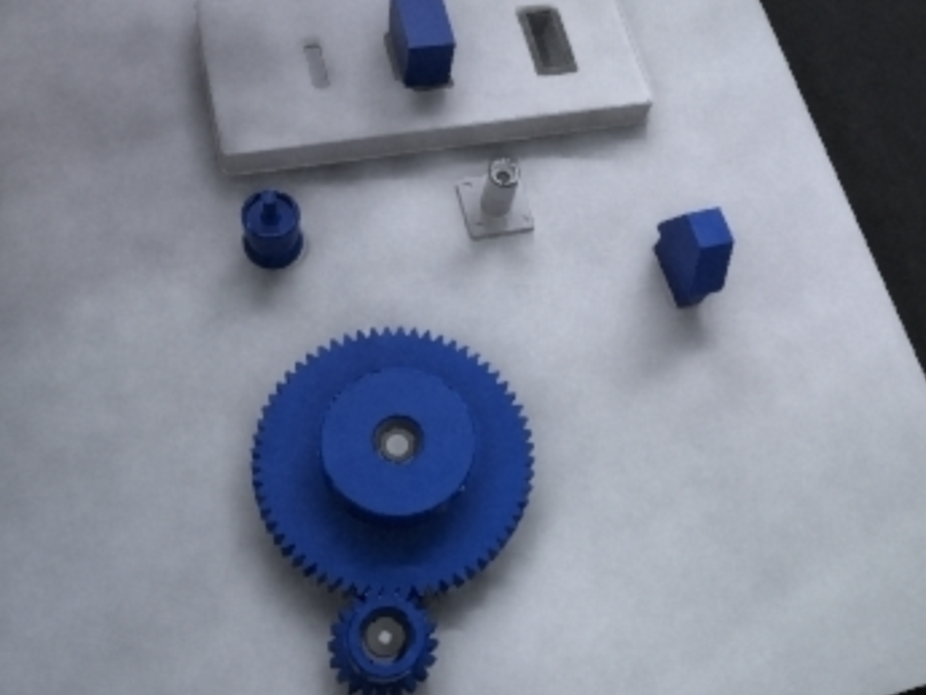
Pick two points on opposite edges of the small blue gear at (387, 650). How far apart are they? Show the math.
Actual size: about 2.2 cm
Edges: (346, 609), (418, 681)
Apparent size = sqrt((418 - 346)^2 + (681 - 609)^2) = 102 px
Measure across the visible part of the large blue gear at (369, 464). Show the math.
Actual size: about 6.2 cm
Edges: (250, 464), (534, 464)
Apparent size = 534 - 250 = 284 px
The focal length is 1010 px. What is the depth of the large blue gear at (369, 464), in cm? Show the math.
Distance from the camera = focal length * actual size / apparent size = 1010 * 6.2 / 284 = 22.0 cm
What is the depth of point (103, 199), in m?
0.249
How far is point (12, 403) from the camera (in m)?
0.225
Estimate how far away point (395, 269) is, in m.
0.255
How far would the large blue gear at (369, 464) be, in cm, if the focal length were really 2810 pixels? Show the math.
Distance from the camera = focal length * actual size / apparent size = 2810 * 6.2 / 284 = 61.3 cm
